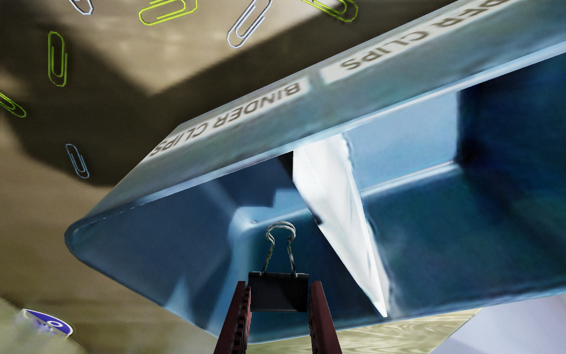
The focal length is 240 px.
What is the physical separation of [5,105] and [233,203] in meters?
0.157

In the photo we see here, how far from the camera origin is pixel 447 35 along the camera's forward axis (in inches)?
3.26

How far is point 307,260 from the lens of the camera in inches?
7.13

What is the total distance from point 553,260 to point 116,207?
19.9cm

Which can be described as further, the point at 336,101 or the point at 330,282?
the point at 330,282

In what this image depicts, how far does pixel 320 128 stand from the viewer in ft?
0.212

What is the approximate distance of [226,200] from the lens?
0.197 meters

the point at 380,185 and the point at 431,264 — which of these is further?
the point at 380,185

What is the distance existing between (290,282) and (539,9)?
142 mm

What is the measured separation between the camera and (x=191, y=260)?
0.486 feet

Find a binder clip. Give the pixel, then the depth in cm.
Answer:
(266, 297), 13.3 cm

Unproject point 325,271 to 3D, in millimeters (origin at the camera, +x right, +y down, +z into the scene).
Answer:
(30, 66, 170)

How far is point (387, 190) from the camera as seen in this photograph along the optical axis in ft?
0.624

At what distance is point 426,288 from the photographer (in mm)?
139

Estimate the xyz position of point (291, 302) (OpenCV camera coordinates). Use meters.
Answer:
(0.005, 0.068, 0.132)

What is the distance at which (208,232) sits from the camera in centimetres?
16.8

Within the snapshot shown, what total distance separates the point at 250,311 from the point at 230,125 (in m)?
0.097

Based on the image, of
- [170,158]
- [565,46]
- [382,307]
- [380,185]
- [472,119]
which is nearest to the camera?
[565,46]

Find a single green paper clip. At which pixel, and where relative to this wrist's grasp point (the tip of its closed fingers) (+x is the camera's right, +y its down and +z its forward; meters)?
(152, 6), offset (-0.062, -0.151, -0.015)
